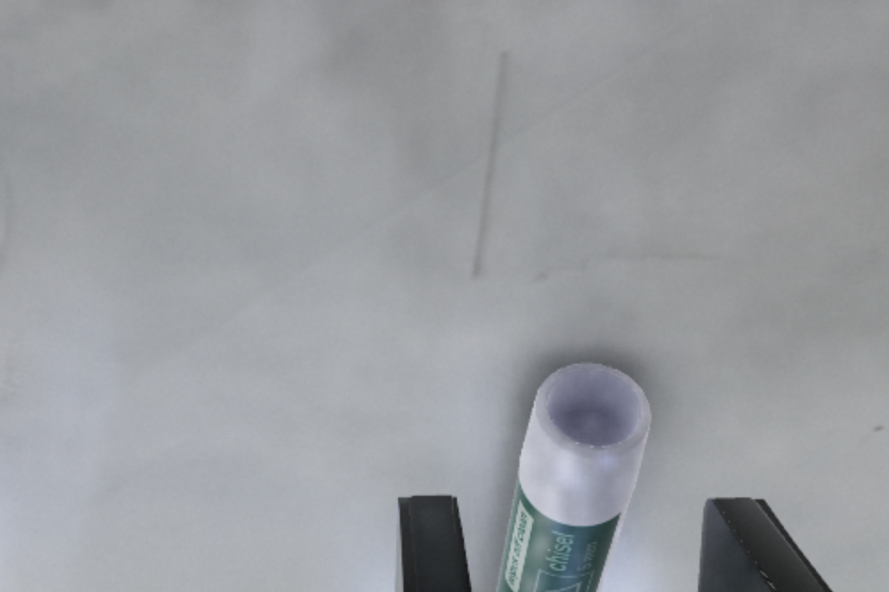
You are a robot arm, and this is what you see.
Input: Need depth of the point at (106, 489) from the camera. In cm, please. Leave out the unit.
Output: 20.3
Input: sideways offset the point at (106, 489) vs gripper
In cm, please.
Output: left 6.6
Input: Suppose you drive the end effector forward by 3 cm. Would you still come up short of the point at (650, 591)? True or false?
Output: true
Input: does the tool need to go right to center on the point at (650, 591)
True or false?
Output: true
Input: Please find the distance between the green marker and the gripper's fingertips. In cm, please. Leave out the unit.
Output: 1.0
